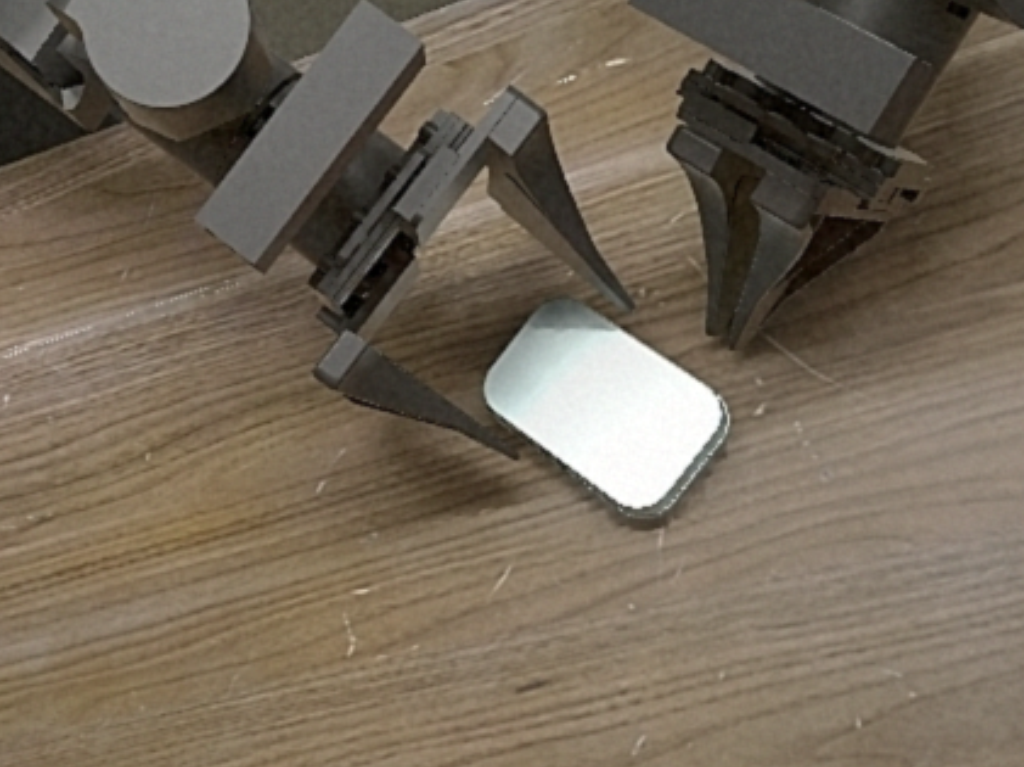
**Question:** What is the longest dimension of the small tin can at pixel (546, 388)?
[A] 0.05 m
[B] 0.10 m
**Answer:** B

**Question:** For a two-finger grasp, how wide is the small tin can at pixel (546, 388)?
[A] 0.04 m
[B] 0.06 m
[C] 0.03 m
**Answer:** B

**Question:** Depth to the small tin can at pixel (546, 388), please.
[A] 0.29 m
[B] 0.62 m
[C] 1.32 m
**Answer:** B

